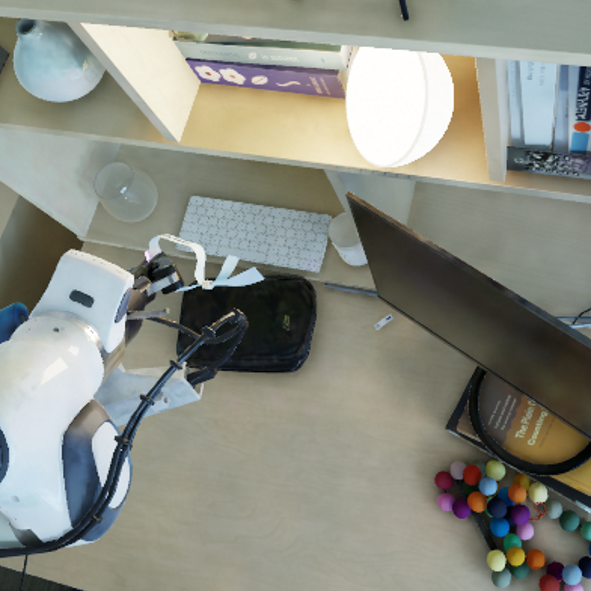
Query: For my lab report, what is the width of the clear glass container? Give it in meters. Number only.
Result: 0.12
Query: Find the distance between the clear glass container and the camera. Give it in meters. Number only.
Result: 1.39
